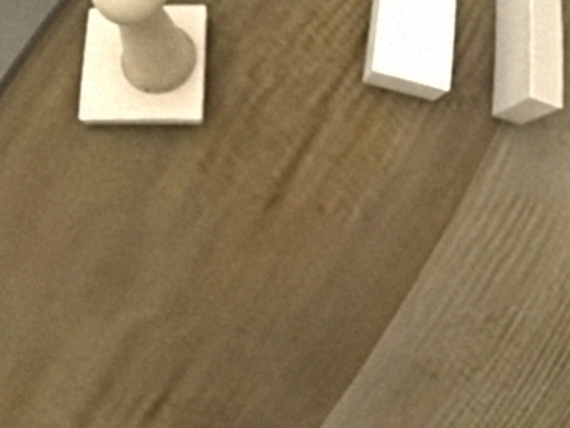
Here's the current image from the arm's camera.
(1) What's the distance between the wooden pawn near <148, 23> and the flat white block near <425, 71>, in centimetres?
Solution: Roughly 10.0 cm in a straight line.
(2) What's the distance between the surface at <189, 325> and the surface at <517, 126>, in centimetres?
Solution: Roughly 15.4 cm in a straight line.
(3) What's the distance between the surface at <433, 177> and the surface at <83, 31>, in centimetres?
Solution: Roughly 14.7 cm in a straight line.
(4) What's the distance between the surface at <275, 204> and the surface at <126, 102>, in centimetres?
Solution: Roughly 6.5 cm in a straight line.
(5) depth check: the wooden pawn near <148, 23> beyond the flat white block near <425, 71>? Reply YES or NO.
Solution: NO
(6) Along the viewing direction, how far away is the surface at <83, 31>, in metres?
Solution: It's roughly 0.174 m from the lens.
